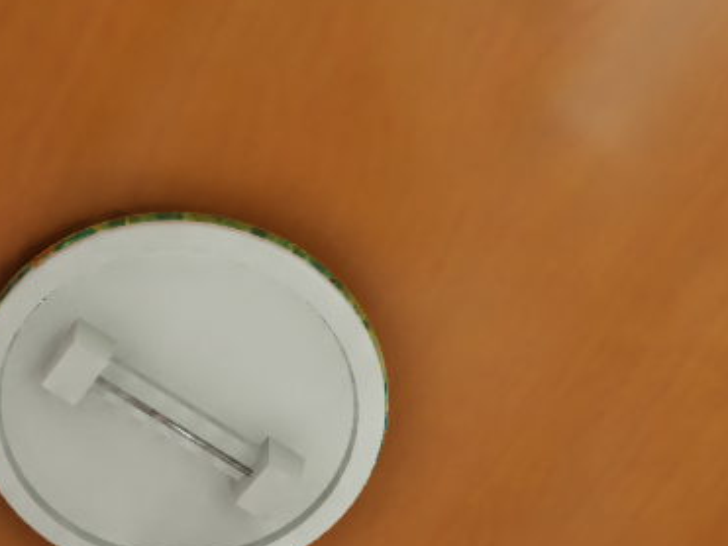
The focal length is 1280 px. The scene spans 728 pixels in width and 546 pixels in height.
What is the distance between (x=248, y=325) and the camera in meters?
0.13

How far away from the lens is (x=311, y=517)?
138 mm

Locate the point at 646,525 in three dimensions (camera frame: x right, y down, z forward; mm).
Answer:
(30, 27, 149)

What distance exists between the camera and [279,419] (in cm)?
13.4

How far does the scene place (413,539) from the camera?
0.484 feet

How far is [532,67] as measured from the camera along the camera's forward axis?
12.4 cm

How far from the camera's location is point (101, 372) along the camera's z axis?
4.92 inches

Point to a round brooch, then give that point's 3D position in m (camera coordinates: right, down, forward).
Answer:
(277, 382), at (-0.009, 0.011, 0.132)

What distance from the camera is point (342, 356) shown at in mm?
131

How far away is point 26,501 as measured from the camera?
134mm
